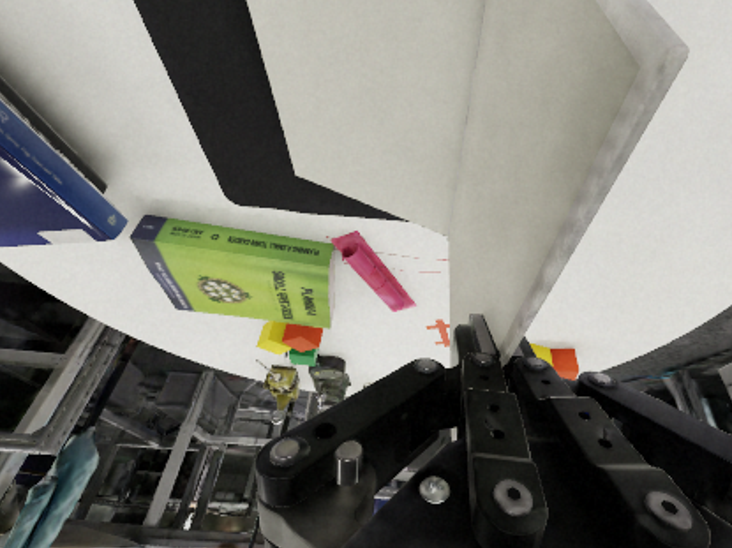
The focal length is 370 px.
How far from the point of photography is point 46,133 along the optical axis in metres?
0.441

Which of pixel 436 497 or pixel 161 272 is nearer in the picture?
pixel 436 497

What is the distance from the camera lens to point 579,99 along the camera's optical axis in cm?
6.8

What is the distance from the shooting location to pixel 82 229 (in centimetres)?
45.1

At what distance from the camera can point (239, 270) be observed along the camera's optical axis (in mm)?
546

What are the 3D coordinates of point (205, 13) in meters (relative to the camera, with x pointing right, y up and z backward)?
(-0.124, 0.211, -0.329)

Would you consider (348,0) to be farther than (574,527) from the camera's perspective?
Yes

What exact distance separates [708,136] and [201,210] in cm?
58.6

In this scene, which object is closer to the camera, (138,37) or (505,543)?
(505,543)

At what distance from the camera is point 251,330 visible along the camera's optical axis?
0.797 metres

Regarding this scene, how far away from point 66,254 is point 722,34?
85.6cm

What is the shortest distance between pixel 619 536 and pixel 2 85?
1.845ft

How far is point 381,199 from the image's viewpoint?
0.352m

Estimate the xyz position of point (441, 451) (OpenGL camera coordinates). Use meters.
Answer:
(0.018, -0.040, -0.080)

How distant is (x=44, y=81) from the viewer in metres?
0.409

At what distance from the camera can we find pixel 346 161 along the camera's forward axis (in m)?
0.343

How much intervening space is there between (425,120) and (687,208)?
1.210 ft
